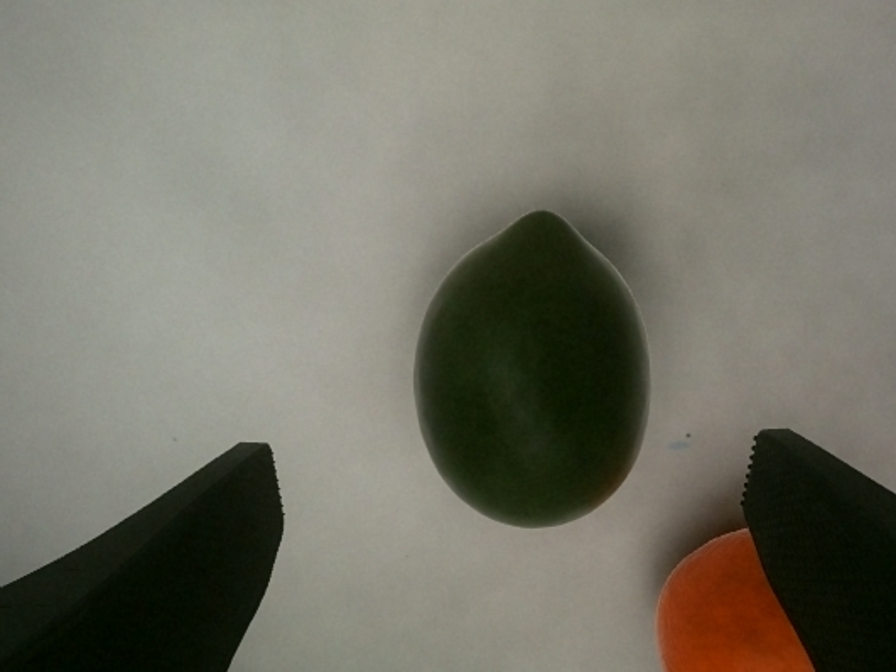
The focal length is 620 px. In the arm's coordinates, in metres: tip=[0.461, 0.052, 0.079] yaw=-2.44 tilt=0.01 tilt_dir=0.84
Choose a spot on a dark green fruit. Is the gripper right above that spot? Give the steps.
Dark green fruit: pixel (523, 321)
Where the gripper would land: (515, 462)
Offset right in the image ≈ 0.003 m
Offset up in the image ≈ 0.028 m
Image right, in the arm's axes = (cos(yaw), sin(yaw)) = (cos(-2.44), sin(-2.44)) = (-0.764, -0.645)
Image up, in the arm's axes = (-sin(yaw), cos(yaw)) = (0.645, -0.764)
Move = offset right · image right + offset up · image up = 0.003 · (-0.764, -0.645) + 0.028 · (0.645, -0.764) = (0.016, -0.023) m
Target = tip + move = (0.461, 0.052) + (0.016, -0.023) = (0.477, 0.029) m
Distance to move = √(0.016² + (-0.023)²) = 0.028 m
Lined up (within 0.02 m)? 0.028 ≥ 0.02, so no
